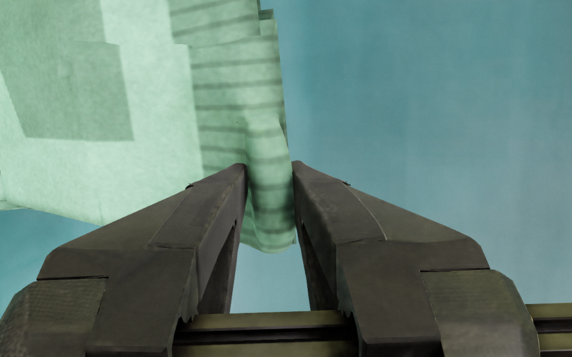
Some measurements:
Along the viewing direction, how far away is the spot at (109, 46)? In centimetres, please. 18.9cm.
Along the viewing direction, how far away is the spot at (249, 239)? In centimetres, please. 17.4cm.
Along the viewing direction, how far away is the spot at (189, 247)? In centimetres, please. 8.9cm.
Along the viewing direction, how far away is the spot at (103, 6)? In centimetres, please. 18.9cm.
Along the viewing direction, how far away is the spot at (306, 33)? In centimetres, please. 53.4cm.
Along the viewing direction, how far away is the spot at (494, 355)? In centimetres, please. 7.1cm.
